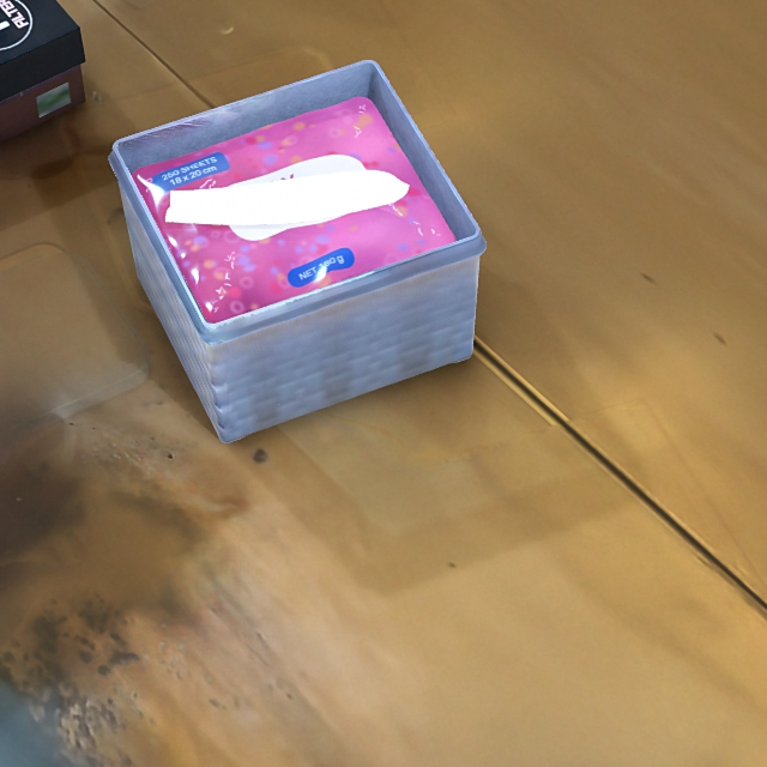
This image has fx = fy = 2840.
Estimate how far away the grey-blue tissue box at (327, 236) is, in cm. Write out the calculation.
Physical span ≈ 15.1 cm
Edge pixels: (149, 299), (456, 191)
Span in the image = sqrt((456 - 149)^2 + (299 - 191)^2) = 325 px
Distance = focal length * physical span / span in the image = 2840 * 15.1 / 325 = 132.0 cm
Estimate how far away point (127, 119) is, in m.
1.408
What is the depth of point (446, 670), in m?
1.197
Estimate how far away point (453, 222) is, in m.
1.265
